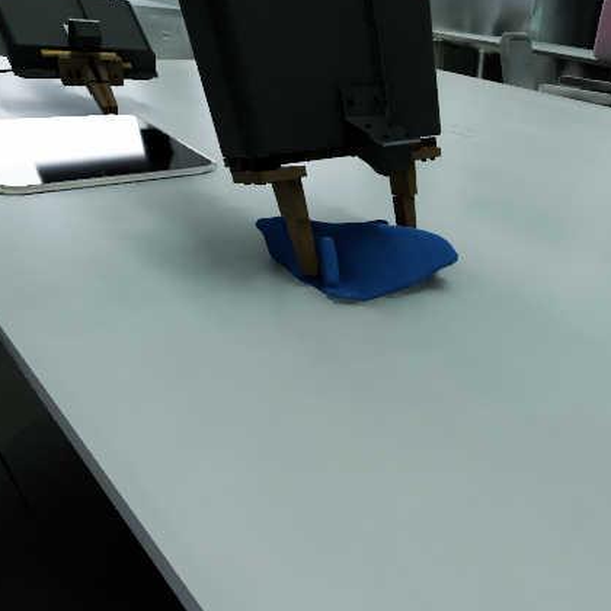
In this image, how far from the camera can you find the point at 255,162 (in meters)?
0.30

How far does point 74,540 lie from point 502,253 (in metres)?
1.02

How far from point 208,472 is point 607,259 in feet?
1.04

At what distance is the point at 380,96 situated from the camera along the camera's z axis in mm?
309

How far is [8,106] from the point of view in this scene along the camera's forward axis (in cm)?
75.6

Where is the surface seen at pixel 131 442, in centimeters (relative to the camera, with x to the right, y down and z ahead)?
(-5.6, 5.4, 23.1)

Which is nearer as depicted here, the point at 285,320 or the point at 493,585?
the point at 493,585

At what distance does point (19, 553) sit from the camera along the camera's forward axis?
1104mm

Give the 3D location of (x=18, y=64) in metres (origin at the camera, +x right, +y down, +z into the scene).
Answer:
(-0.274, -0.262, 0.699)

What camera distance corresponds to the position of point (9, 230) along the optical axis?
0.42 meters

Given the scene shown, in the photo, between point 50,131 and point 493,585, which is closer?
point 493,585

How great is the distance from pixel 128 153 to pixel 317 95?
0.32 meters

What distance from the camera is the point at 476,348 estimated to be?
262 mm

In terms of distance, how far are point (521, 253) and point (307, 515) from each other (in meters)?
0.27

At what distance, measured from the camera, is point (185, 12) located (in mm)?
291

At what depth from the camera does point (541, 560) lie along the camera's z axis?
0.507 feet
